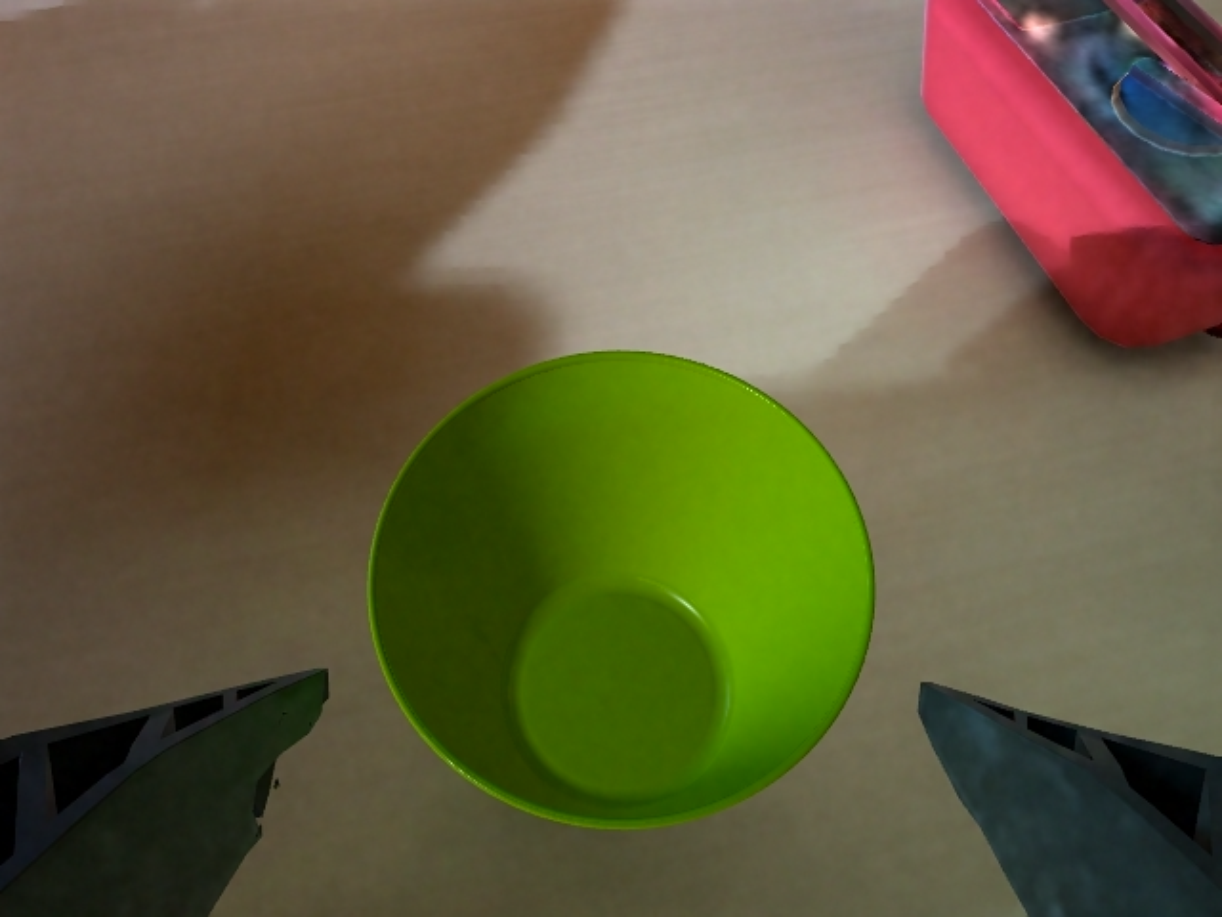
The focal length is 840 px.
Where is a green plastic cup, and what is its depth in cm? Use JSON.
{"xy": [695, 616], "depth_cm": 20.6}
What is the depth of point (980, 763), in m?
0.10
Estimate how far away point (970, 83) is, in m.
0.25
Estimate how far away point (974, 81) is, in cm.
25.0
